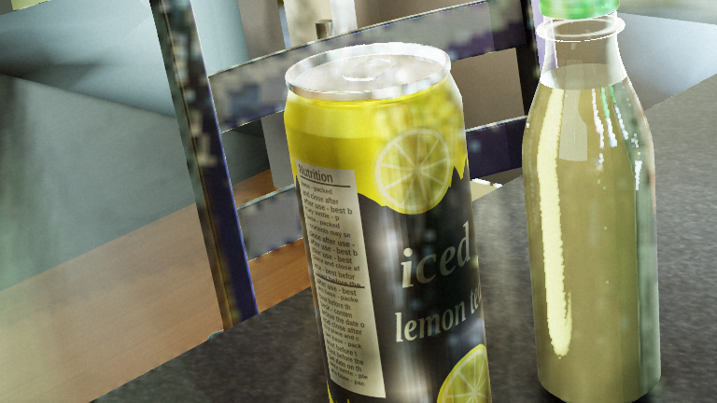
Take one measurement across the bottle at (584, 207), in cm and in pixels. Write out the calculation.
Actual size ≈ 4.6 cm
Edge pixels: (525, 210), (655, 205)
Size in pixels = sqrt((655 - 525)^2 + (210 - 205)^2) = 130 px
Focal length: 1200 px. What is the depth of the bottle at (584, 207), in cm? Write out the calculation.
Distance = focal length * actual size / size in pixels = 1200 * 4.6 / 130 = 42.5 cm
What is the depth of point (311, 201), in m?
0.397
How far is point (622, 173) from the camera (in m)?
0.421
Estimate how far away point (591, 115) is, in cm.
41.7
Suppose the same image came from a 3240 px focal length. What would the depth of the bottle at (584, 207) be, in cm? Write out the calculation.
Distance = focal length * actual size / size in pixels = 3240 * 4.6 / 130 = 114.6 cm
